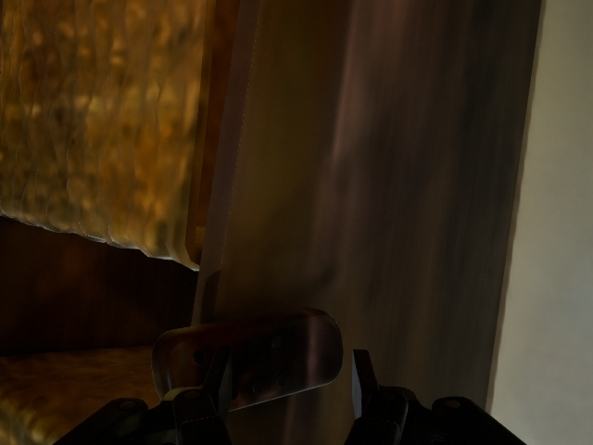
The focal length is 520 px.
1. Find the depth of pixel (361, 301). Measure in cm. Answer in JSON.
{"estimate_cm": 31.1}
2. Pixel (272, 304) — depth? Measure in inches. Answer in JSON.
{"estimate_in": 10.1}
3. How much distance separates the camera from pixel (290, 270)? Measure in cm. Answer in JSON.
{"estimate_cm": 26.3}
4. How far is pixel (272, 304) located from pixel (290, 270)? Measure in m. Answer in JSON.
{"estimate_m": 0.020}
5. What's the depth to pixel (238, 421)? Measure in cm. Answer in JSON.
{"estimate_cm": 24.6}
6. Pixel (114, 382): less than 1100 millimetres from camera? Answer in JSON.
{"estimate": true}
